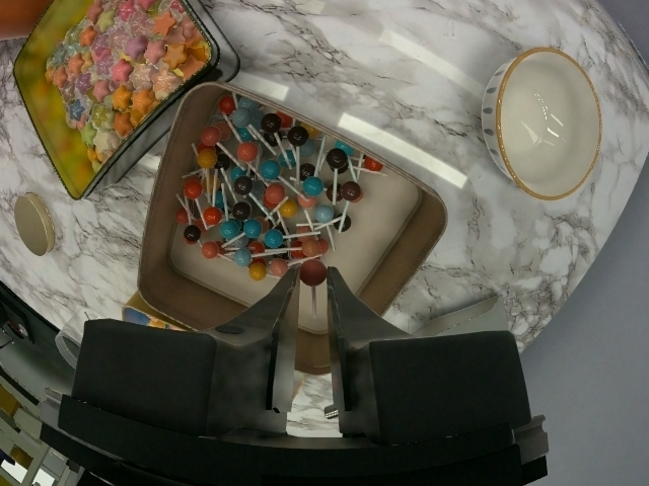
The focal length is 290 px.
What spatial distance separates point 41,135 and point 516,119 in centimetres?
40.7

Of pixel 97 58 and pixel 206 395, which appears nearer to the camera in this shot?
pixel 206 395

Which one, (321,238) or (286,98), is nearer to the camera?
(286,98)

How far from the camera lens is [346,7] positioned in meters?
0.160

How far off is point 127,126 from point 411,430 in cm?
24.7

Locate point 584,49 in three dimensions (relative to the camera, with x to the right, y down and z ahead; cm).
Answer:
(25.4, -19.0, 14.8)

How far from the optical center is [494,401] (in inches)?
1.01

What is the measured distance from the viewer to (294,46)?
0.174 meters

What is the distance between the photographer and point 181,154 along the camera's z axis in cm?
18.2

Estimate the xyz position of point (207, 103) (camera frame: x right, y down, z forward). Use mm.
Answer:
(-85, -101, 179)

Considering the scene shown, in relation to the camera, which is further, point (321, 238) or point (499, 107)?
point (321, 238)

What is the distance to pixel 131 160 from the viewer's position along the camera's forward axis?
7.68 inches

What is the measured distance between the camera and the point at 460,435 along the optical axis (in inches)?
0.90

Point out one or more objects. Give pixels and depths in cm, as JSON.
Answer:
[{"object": "white round container", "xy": [539, 107], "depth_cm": 17.8}, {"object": "lollipop", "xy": [309, 267], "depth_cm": 14.2}]

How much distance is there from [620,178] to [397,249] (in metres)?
0.301

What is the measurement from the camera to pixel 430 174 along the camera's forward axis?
0.215 metres

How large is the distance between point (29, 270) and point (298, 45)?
47.9 cm

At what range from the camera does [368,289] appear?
0.820 ft
